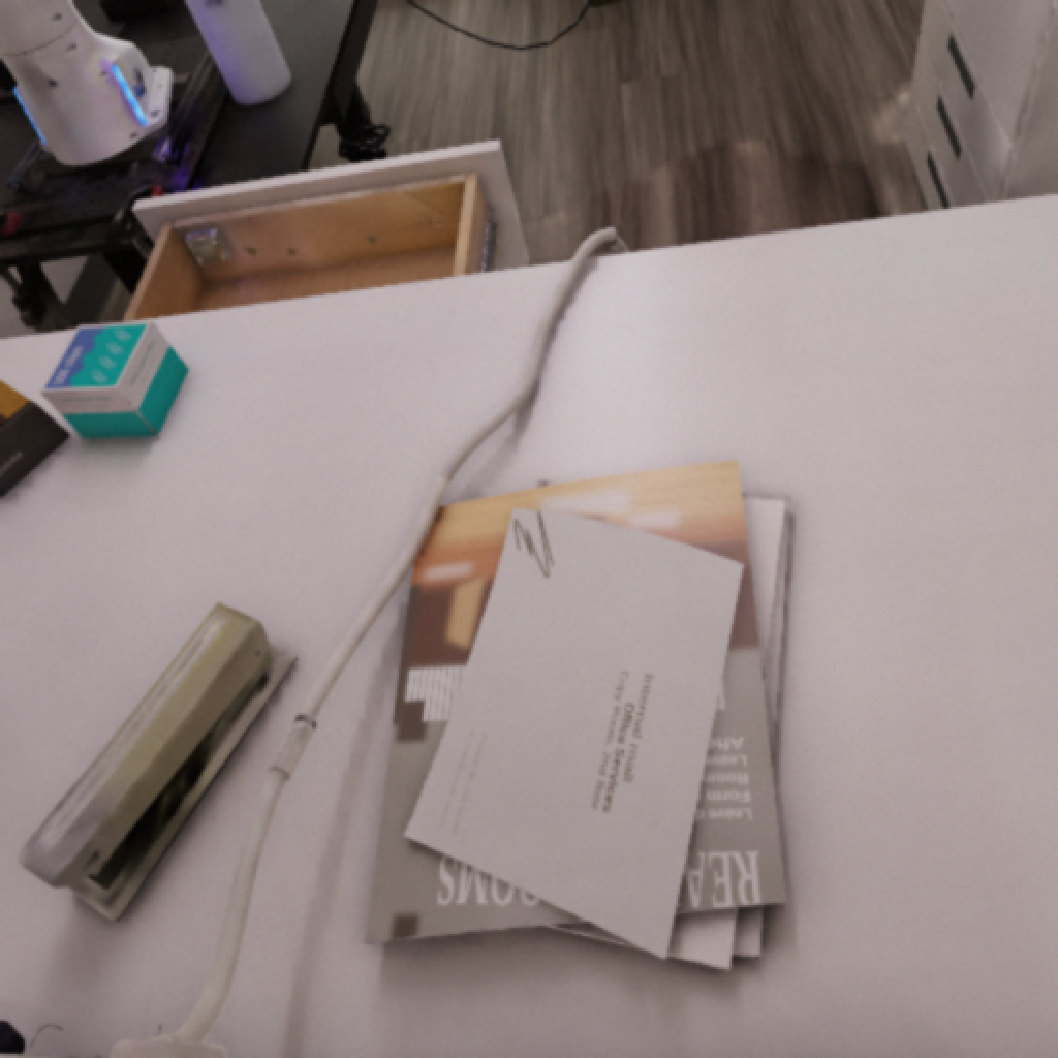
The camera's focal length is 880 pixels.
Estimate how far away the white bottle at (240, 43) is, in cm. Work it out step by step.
Actual size: about 8.8 cm
Opposite edges: (213, 57), (270, 29)
Size in the image = sqrt((270 - 213)^2 + (57 - 29)^2) = 64 px
Depth = focal length * actual size / size in the image = 880 * 8.8 / 64 = 121.0 cm
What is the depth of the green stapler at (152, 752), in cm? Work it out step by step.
Actual size: about 6.4 cm
Opposite edges: (117, 728), (208, 790)
Size in the image = sqrt((208 - 117)^2 + (790 - 728)^2) = 110 px
Depth = focal length * actual size / size in the image = 880 * 6.4 / 110 = 51.2 cm
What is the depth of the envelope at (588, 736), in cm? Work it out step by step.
Actual size: about 21.4 cm
Opposite edges: (535, 896), (655, 535)
Size in the image = sqrt((655 - 535)^2 + (896 - 535)^2) = 380 px
Depth = focal length * actual size / size in the image = 880 * 21.4 / 380 = 49.6 cm
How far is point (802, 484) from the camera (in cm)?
56.3
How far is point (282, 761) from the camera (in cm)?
44.0
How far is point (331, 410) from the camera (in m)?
0.690
